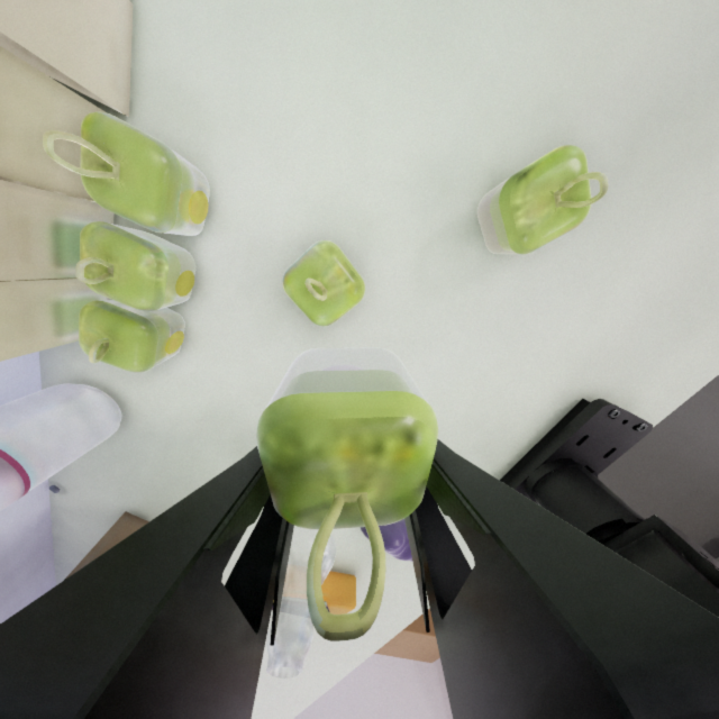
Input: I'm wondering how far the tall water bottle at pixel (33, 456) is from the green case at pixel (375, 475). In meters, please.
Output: 0.262m
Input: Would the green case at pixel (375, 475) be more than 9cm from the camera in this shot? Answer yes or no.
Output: no
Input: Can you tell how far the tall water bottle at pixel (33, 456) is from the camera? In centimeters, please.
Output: 15.5cm
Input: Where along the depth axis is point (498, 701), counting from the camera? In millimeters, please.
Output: 38mm
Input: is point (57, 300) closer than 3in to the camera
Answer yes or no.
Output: no
